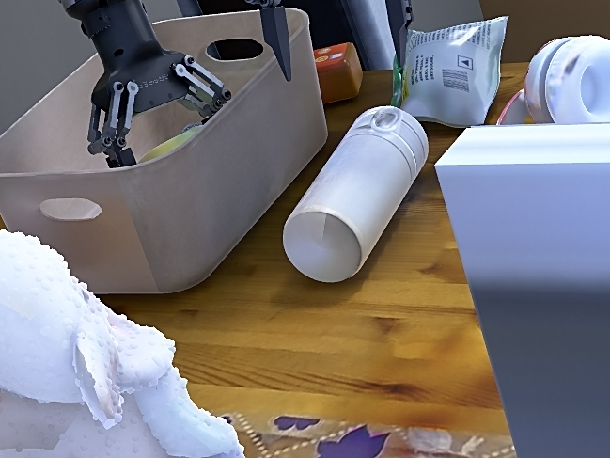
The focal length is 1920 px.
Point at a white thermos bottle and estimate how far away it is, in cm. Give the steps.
Position in the image: (352, 211)
Opposite edges: (320, 170), (391, 217)
Size in the image = sqrt((391 - 320)^2 + (217 - 170)^2) = 85 px
Real size: about 6.5 cm
Distance = focal length * real size / size in the image = 1920 * 6.5 / 85 = 146.8 cm
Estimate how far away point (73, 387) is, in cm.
114.1
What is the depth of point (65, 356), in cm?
112.4
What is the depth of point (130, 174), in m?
1.465
